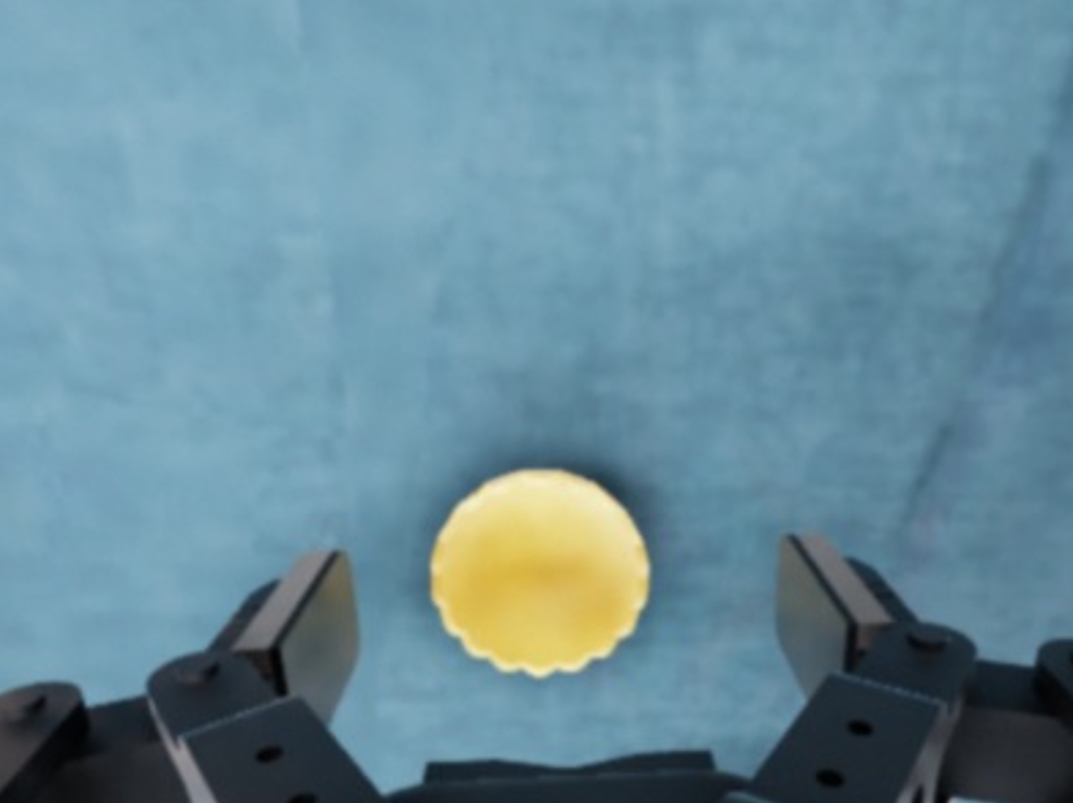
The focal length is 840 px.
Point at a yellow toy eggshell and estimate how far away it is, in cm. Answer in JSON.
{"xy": [501, 550], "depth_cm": 19.3}
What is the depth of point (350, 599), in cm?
14.9
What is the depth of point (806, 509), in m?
0.196
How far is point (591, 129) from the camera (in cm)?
16.6
